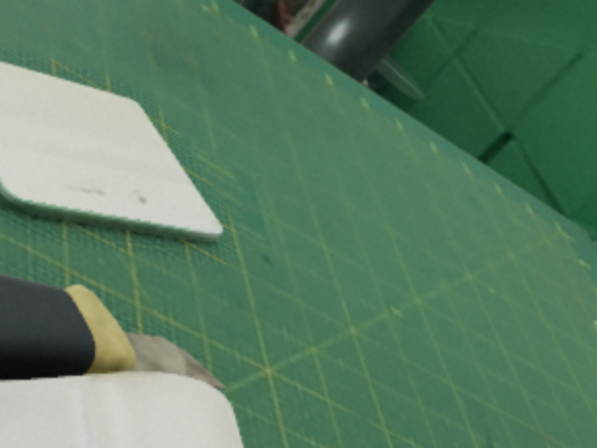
The camera depth at the white rectangular slab seen at (9, 135) is 421 millimetres.
Measured from the camera, the point at (54, 21) is 525 millimetres away.
The estimated depth of the point at (5, 391) from the camera is 305 millimetres.
